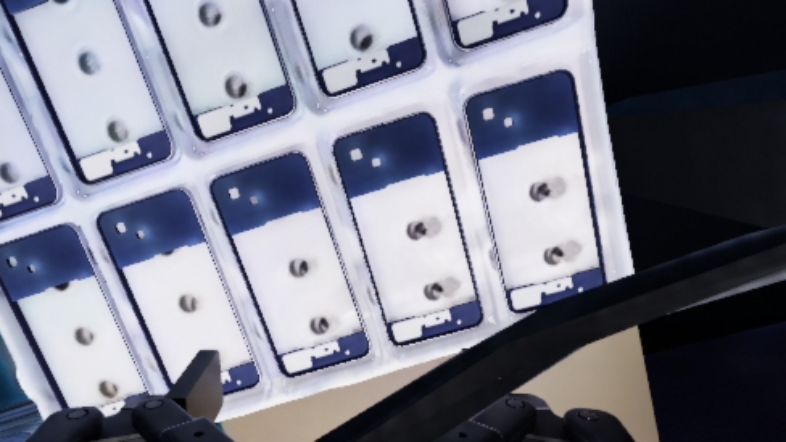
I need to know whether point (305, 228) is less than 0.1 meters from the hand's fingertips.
Nope.
